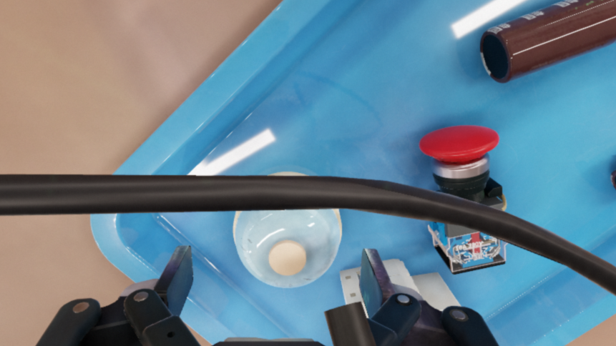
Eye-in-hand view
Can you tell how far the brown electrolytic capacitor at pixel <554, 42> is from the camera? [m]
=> 0.179
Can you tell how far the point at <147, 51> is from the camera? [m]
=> 0.201
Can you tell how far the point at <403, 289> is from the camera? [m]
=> 0.158
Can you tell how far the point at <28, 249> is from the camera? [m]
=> 0.237
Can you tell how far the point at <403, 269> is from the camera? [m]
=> 0.236
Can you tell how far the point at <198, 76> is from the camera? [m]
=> 0.207
